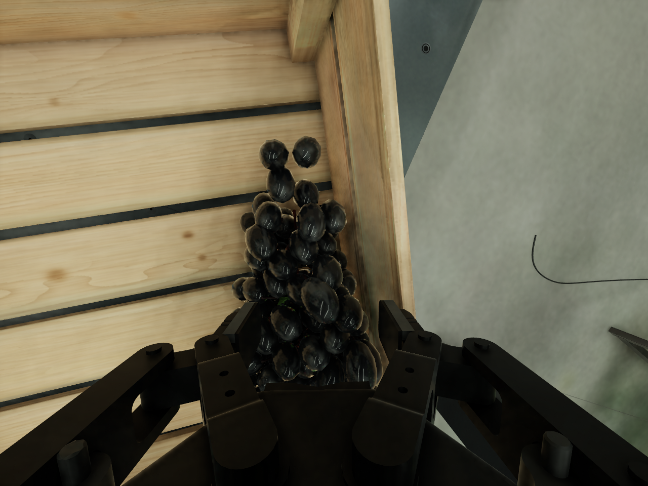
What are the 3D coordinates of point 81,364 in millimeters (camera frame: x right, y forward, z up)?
(-220, 253, -110)

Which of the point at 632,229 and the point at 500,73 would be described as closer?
the point at 500,73

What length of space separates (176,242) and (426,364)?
0.778 ft

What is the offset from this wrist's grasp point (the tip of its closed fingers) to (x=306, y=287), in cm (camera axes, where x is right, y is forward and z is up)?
(-0.7, 0.5, 1.6)

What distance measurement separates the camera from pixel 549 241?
3.048 ft

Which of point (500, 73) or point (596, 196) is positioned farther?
point (596, 196)

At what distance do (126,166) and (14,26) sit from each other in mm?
103

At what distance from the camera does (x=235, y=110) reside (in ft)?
0.813

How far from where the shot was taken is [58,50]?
211 mm

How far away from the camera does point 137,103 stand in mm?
226

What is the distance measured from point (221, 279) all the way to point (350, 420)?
0.758 feet

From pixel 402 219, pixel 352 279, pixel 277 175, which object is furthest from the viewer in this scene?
pixel 352 279

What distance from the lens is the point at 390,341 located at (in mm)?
126

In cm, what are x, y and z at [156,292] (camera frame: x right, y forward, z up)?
(-15.8, 26.4, -4.7)

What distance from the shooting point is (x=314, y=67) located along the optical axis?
24.8cm

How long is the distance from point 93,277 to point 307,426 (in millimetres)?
263

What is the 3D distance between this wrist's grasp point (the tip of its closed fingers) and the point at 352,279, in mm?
62

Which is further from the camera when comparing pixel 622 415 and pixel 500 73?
pixel 622 415

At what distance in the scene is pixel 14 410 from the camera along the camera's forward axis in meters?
0.249

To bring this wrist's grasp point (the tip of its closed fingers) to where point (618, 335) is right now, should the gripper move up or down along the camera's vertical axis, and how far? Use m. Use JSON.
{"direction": "down", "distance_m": 0.295}

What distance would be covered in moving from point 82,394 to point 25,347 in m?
0.257

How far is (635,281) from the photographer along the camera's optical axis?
103.9 cm

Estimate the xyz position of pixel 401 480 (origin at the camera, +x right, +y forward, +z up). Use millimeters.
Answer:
(14, 49, -42)

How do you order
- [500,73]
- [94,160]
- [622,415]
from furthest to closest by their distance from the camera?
[622,415] → [500,73] → [94,160]

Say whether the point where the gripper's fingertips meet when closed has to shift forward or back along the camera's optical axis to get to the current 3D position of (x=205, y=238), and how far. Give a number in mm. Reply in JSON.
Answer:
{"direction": "forward", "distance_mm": 105}

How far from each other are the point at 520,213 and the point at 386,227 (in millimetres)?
941

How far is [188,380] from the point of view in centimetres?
9.9
